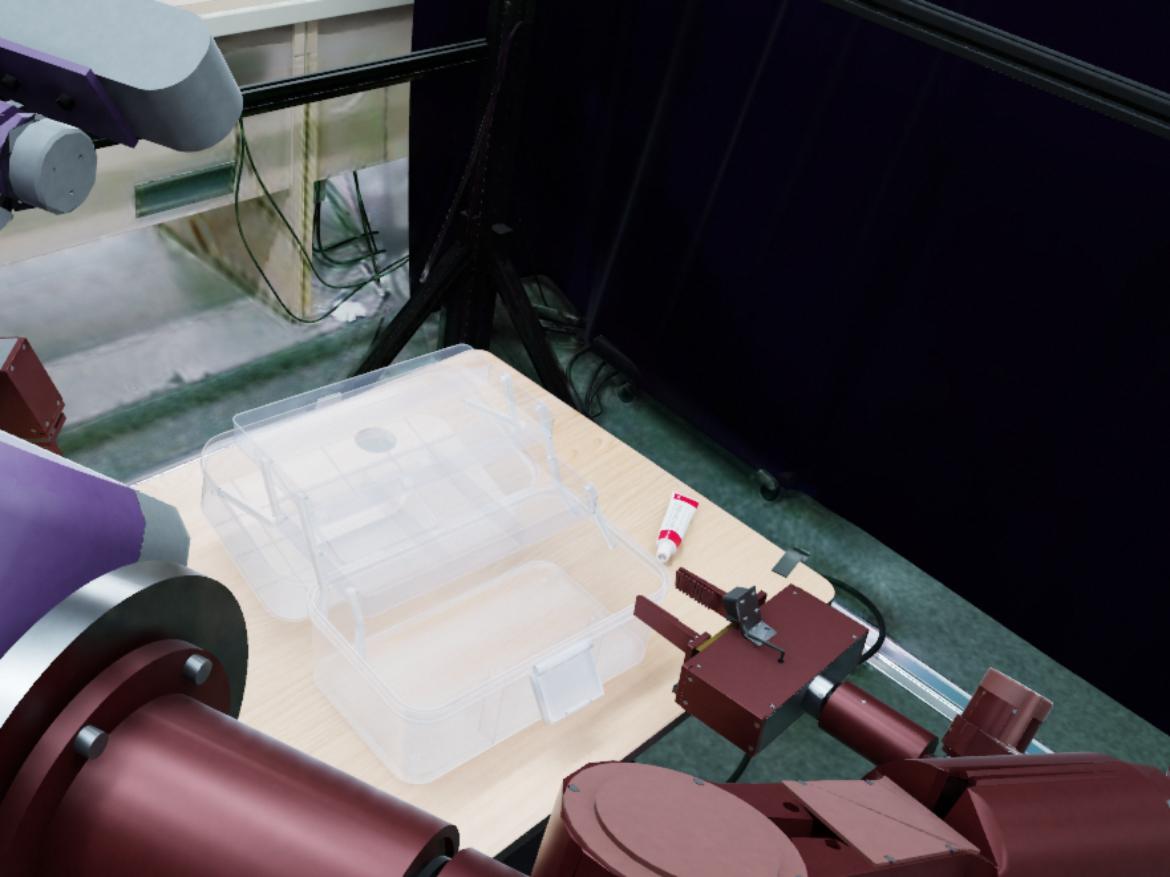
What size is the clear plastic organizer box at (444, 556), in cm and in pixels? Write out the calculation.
Real span: about 40.0 cm
Endpoints: (329, 385), (555, 722)
Apparent span = sqrt((555 - 329)^2 + (722 - 385)^2) = 406 px
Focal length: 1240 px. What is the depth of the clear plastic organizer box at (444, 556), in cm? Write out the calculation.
Distance from the camera = focal length * real span / apparent span = 1240 * 40.0 / 406 = 122.2 cm
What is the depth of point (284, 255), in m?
2.64
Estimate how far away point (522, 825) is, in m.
1.07
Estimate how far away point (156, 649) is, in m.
0.45
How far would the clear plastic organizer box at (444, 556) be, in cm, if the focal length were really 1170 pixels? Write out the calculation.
Distance from the camera = focal length * real span / apparent span = 1170 * 40.0 / 406 = 115.3 cm
